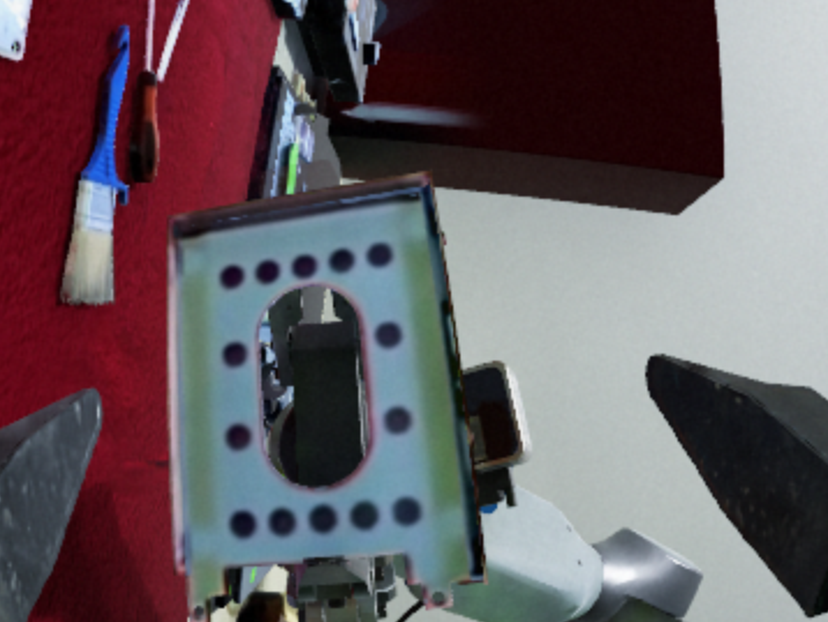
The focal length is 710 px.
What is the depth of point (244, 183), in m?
0.793
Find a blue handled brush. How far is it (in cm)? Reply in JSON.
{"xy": [95, 274], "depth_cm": 45.3}
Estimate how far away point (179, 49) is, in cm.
56.9
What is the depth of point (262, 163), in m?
0.808
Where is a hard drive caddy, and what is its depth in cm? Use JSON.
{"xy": [415, 412], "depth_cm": 16.7}
